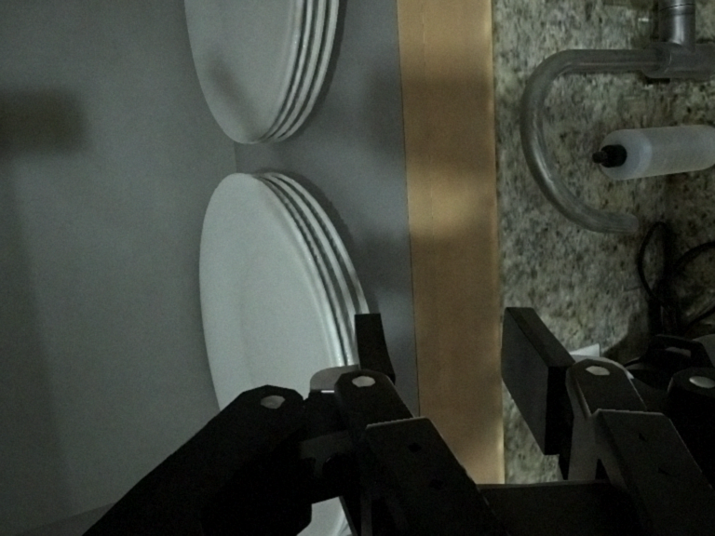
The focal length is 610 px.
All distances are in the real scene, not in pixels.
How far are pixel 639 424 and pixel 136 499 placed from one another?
0.258 feet

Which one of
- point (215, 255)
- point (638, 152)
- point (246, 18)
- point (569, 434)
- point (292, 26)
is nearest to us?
point (569, 434)

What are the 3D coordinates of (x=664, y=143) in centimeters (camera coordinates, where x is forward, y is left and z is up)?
(75.1, -37.8, 15.3)

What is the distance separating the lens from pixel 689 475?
8.7 centimetres

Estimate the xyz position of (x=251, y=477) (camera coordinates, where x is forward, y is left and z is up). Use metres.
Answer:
(0.121, 0.021, -0.042)

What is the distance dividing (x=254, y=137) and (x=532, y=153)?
0.351 m

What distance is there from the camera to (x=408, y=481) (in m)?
0.086

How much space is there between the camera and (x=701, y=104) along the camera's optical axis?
0.833 meters

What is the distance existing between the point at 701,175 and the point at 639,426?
879mm

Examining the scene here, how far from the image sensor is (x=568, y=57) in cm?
67.7

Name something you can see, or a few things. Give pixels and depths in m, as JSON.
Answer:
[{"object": "white soap bottle", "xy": [676, 151], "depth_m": 0.763}, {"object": "faucet spout", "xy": [563, 60], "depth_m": 0.672}, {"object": "black power cord", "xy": [663, 281], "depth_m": 0.902}, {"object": "steel faucet", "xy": [686, 58], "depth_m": 0.764}]

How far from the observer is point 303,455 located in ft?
0.377

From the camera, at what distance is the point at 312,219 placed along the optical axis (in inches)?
14.28

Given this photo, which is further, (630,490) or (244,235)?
(244,235)

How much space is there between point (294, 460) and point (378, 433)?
0.081 ft

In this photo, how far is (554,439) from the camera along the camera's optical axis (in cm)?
13.7

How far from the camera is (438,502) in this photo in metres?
0.082

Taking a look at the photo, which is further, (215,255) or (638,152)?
(638,152)
